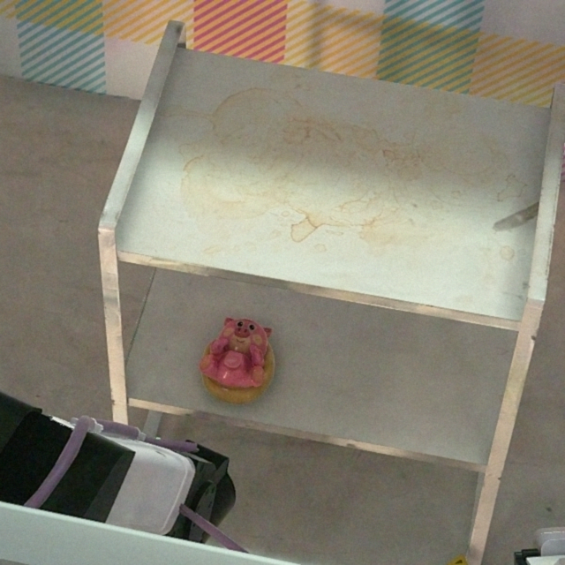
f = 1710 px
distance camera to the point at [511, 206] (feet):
3.8
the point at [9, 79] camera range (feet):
5.5
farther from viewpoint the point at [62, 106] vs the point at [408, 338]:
point at [62, 106]
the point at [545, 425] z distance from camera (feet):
4.8
